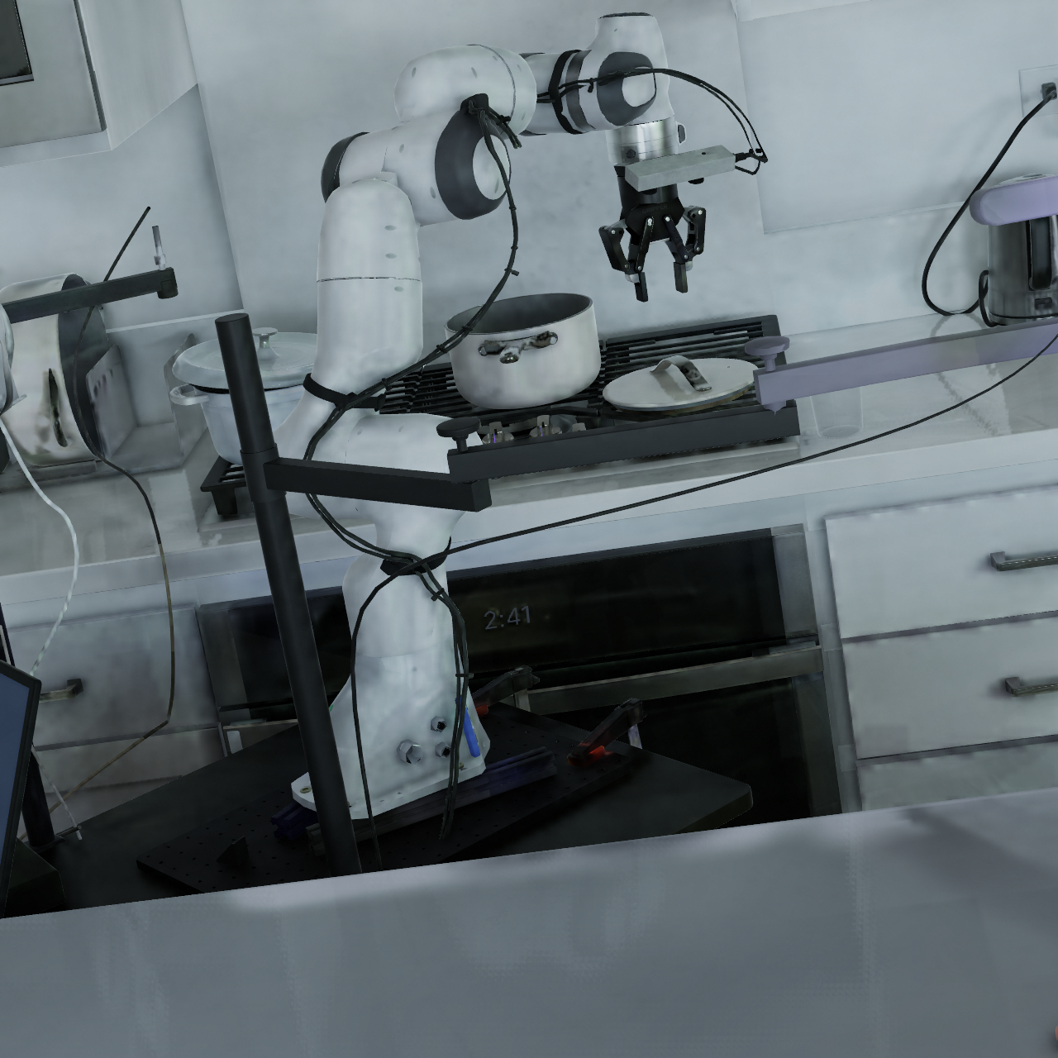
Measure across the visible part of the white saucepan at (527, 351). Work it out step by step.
Physical span ≈ 19.5 cm
Edge pixels: (451, 362), (598, 341)
Apparent span = √((598 - 451)² + (362 - 341)²) = 148 px
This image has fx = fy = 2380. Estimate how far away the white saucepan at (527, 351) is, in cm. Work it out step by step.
Depth = focal length × physical span / apparent span = 2380 × 19.5 / 148 = 313.6 cm
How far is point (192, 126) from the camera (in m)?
3.420
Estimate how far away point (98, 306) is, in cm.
350.4
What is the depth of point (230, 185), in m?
3.419
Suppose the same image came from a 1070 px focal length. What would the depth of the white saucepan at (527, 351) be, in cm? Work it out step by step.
Depth = focal length × physical span / apparent span = 1070 × 19.5 / 148 = 141.0 cm
